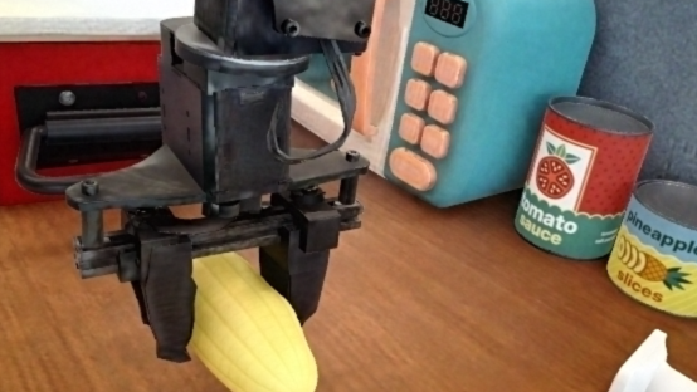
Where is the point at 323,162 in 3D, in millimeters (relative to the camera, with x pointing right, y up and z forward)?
(-8, 12, 244)

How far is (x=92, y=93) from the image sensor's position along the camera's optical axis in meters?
0.363

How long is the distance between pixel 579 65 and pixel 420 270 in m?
0.177

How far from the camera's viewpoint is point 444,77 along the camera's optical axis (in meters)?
0.397

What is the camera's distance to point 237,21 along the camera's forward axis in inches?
7.37

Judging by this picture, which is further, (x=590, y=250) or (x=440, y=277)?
(x=590, y=250)

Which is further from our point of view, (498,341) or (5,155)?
(5,155)

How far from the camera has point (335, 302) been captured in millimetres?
331

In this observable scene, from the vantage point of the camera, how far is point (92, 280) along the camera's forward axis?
31.9cm

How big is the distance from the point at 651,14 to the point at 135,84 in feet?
0.991

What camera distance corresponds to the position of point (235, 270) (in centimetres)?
24.8

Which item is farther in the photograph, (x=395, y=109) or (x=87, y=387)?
(x=395, y=109)

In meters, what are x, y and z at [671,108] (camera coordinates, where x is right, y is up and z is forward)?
(0.195, 0.053, 0.415)

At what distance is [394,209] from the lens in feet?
1.414

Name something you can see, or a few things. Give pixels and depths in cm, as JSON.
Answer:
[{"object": "small pineapple can", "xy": [686, 274], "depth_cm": 35.2}]

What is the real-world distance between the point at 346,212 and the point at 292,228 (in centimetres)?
2.4

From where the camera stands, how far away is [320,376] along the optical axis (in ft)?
0.923

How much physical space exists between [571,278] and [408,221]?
99 millimetres
